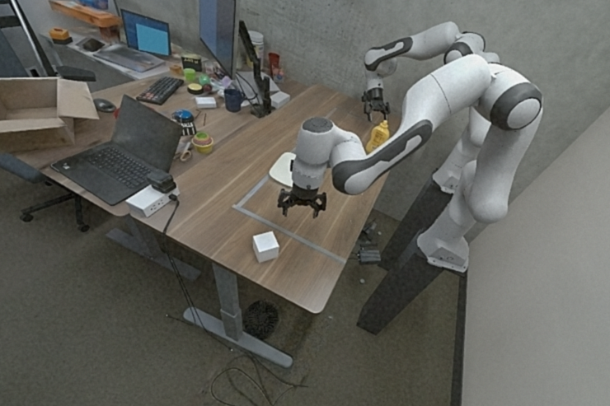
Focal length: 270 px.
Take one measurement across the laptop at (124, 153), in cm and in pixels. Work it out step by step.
True size: about 38.4 cm
Edge pixels: (87, 190), (164, 116)
Size in the image = sqrt((164 - 87)^2 + (190 - 116)^2) = 107 px
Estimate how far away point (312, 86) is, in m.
1.83
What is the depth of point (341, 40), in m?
1.67
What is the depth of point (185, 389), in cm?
130.6
